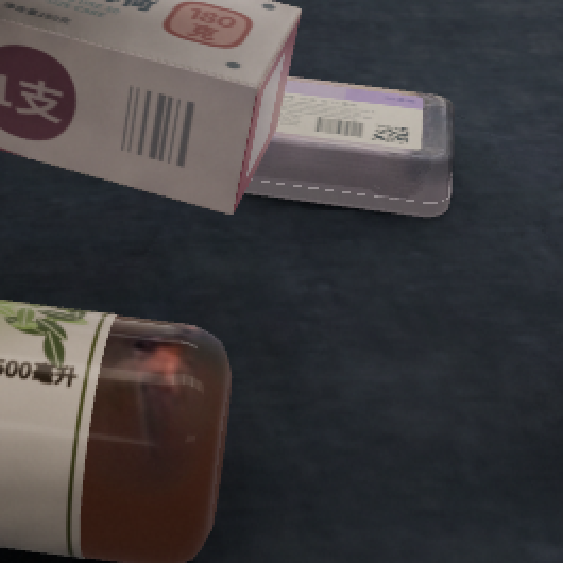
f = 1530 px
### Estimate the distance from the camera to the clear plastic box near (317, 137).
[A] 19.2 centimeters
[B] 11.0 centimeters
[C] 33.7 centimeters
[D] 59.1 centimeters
[D]

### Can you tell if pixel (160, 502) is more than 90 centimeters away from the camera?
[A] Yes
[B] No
[B]

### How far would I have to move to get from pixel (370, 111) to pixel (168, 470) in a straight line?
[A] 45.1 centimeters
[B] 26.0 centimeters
[B]

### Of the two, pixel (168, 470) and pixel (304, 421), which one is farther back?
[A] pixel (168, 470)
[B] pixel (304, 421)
[B]

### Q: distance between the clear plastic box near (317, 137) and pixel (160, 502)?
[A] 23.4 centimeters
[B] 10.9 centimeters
[A]

